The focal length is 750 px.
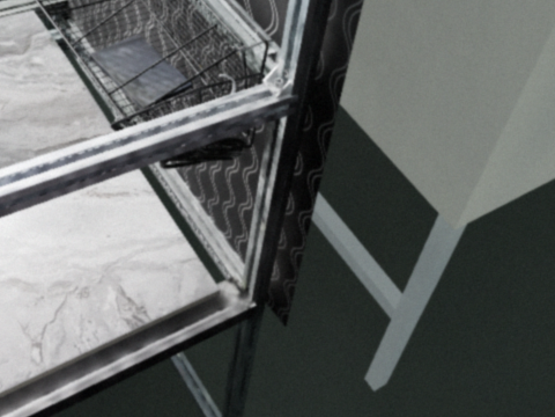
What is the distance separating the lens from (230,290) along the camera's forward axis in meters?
1.131

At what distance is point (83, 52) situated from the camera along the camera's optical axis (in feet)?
4.770

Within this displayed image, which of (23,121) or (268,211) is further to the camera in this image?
(23,121)

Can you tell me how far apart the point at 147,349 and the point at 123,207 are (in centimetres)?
23.8

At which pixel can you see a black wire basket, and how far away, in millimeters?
(238, 49), 827 millimeters

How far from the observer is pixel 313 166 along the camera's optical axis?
2.945ft

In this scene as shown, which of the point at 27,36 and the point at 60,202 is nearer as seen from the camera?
the point at 60,202

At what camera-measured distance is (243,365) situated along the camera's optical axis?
1286 millimetres

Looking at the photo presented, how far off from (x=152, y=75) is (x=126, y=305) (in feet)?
1.075

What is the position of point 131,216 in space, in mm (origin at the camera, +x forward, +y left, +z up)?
(1172, 223, -11)

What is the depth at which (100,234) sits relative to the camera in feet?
3.752

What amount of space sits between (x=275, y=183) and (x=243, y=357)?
44.7cm

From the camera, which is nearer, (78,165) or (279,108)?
(78,165)

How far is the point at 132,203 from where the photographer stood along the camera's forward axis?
1.187 metres

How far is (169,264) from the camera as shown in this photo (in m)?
1.124

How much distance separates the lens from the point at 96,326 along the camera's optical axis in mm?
1049

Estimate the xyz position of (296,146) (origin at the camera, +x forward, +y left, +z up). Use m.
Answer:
(0.879, -0.022, 0.072)

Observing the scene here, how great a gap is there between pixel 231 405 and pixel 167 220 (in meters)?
0.426
